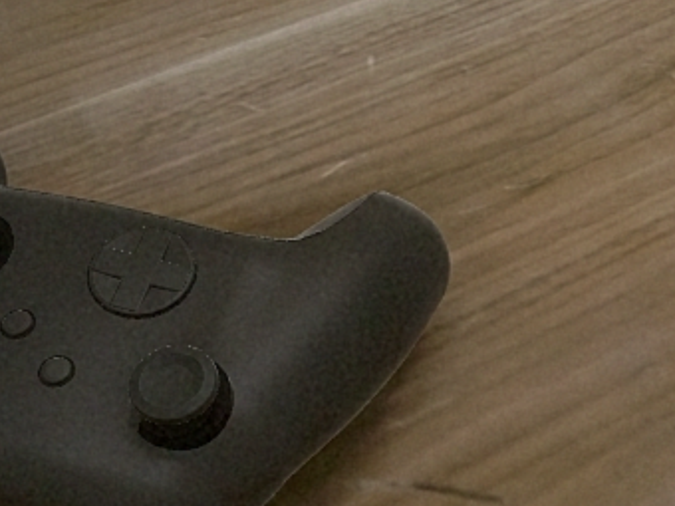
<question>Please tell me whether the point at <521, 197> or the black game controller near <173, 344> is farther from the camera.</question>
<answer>point at <521, 197></answer>
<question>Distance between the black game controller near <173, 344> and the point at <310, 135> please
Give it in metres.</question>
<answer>0.114</answer>
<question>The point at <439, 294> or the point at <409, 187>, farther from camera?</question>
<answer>point at <409, 187></answer>
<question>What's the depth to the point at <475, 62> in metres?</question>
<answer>0.357</answer>
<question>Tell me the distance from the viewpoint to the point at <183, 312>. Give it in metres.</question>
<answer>0.250</answer>
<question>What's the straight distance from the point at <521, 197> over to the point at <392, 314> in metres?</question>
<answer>0.079</answer>
